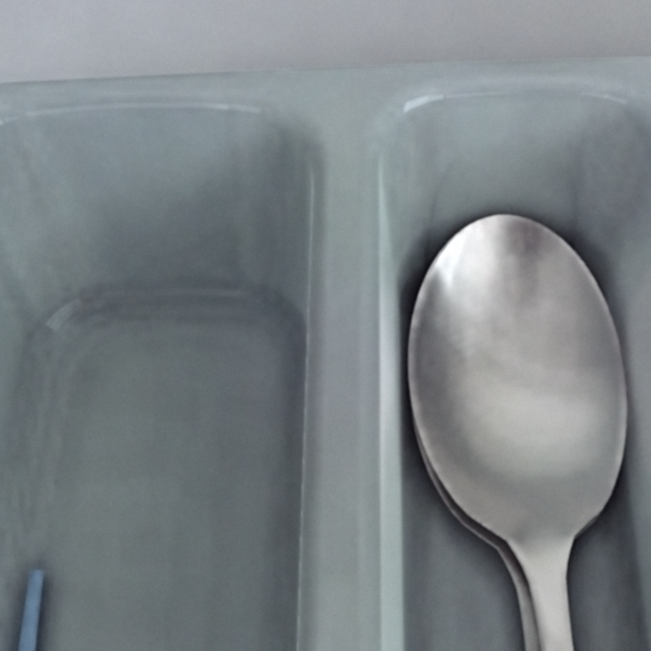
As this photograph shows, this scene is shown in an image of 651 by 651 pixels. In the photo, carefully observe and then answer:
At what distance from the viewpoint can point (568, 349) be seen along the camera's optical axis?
20.9cm

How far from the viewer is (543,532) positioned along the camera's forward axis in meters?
0.184

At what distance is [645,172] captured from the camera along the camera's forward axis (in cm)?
19.0

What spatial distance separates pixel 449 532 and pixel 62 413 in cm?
8.8

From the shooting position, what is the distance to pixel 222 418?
8.62 inches

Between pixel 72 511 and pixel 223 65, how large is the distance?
5.05 inches

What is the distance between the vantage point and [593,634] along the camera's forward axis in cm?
19.1

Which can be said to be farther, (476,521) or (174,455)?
(174,455)

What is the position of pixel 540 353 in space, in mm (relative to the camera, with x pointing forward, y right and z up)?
(211, 46, -6)

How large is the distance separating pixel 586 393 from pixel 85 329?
0.113m

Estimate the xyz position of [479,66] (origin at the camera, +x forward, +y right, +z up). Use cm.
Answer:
(19.0, 2.9, 4.9)

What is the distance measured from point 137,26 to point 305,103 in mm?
114

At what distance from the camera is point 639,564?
0.191 m

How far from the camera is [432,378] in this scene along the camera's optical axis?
0.207 metres

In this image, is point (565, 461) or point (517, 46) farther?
point (517, 46)

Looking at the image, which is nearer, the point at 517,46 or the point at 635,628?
the point at 635,628

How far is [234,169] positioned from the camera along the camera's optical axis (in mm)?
203
